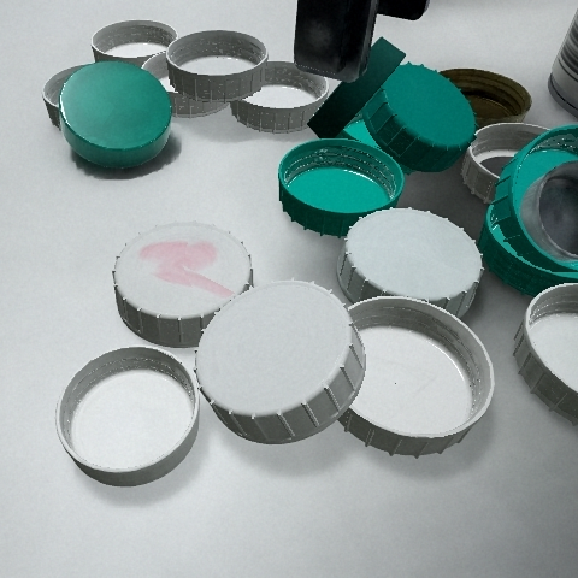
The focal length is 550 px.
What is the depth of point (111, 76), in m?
0.204
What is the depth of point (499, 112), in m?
0.227
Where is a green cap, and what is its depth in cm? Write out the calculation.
Location: (434, 114)
Edges: (381, 84), (462, 154)
Apparent size = √((462 - 381)² + (154 - 84)²) = 107 px
Physical size ≈ 3.6 cm
Distance = focal length · physical size / apparent size = 550 · 3.6 / 107 = 18.5 cm
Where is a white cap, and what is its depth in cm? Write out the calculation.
Location: (269, 395)
Edges: (213, 408), (350, 313)
Apparent size = √((350 - 213)² + (408 - 313)²) = 167 px
Physical size ≈ 3.7 cm
Distance = focal length · physical size / apparent size = 550 · 3.7 / 167 = 12.2 cm
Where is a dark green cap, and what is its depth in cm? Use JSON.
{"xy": [344, 98], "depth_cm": 18.6}
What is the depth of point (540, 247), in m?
0.154
